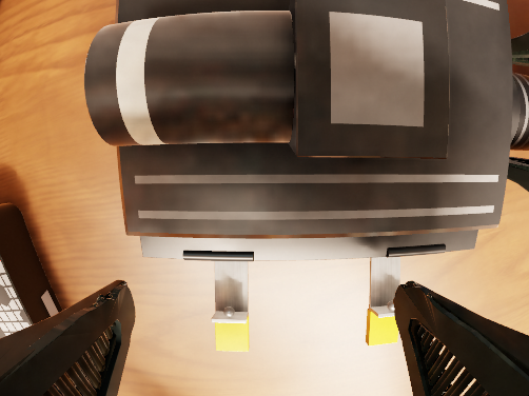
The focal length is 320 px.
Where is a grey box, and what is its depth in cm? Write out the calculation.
Position in the image: (236, 338)
Endpoints: (214, 306), (248, 306)
Apparent size = 248 − 214 = 34 px
Physical size ≈ 1.6 cm
Distance from the camera = focal length × physical size ÷ apparent size = 320 × 1.6 ÷ 34 = 15.1 cm
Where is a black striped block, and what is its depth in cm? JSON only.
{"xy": [273, 131], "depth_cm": 6.3}
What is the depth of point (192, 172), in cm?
9.0
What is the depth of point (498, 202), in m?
0.091
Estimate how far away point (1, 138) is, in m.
0.188
